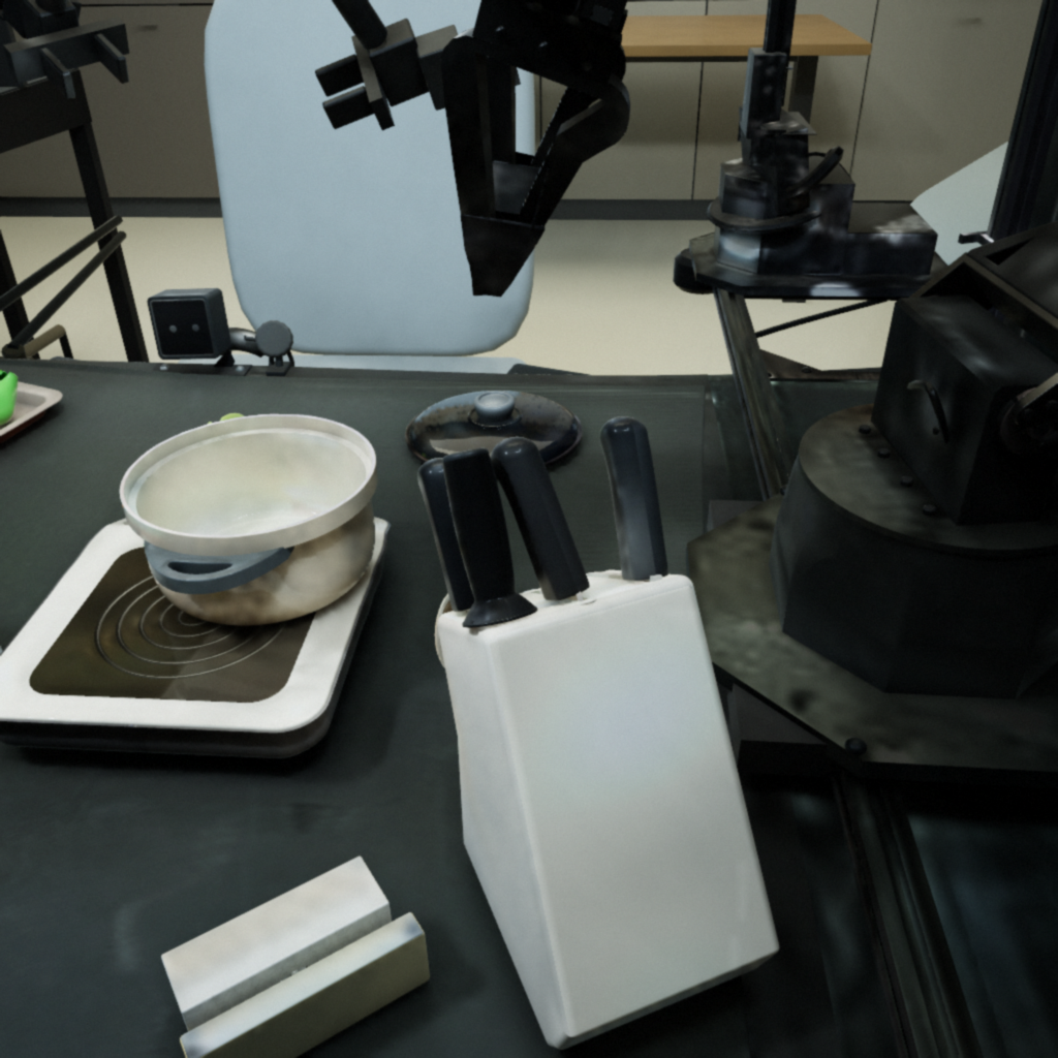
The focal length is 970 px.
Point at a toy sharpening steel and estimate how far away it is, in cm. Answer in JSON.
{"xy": [491, 542], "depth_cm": 29.0}
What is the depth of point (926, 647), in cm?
38.8
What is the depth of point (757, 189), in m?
0.835
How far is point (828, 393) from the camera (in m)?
0.726
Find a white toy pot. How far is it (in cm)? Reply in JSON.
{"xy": [302, 524], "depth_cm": 41.5}
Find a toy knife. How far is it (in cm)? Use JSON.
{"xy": [623, 474], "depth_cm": 30.6}
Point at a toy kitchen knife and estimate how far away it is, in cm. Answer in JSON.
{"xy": [522, 475], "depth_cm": 29.6}
